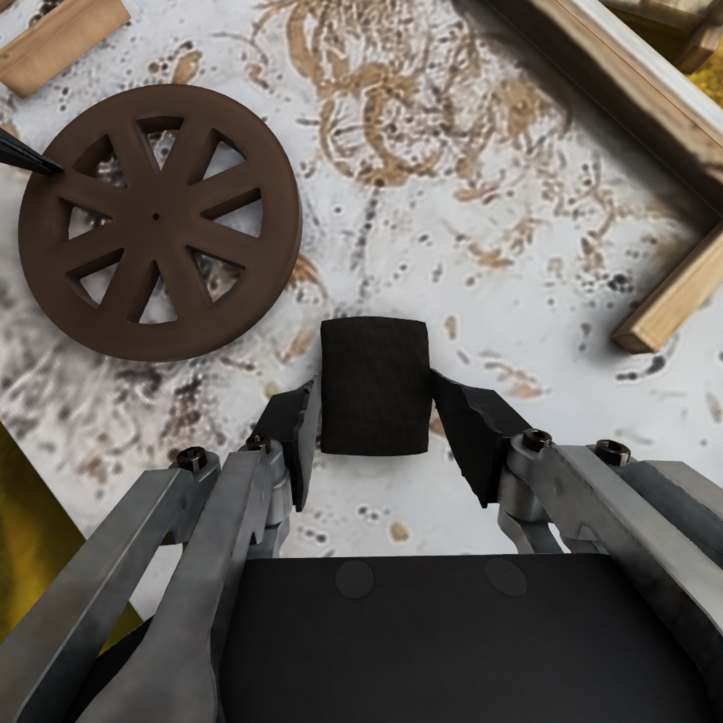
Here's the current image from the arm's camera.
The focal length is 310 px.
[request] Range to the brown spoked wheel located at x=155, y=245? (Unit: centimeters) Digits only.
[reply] 13.2
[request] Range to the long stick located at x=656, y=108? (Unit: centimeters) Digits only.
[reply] 13.2
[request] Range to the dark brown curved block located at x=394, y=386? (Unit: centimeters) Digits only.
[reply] 12.4
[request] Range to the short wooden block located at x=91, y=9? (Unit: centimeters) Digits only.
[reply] 13.7
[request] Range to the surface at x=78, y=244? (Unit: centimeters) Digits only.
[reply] 13.2
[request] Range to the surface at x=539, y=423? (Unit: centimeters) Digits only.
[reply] 13.4
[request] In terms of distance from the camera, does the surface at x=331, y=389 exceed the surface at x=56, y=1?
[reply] No.
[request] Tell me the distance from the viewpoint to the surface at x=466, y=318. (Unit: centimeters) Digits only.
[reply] 13.8
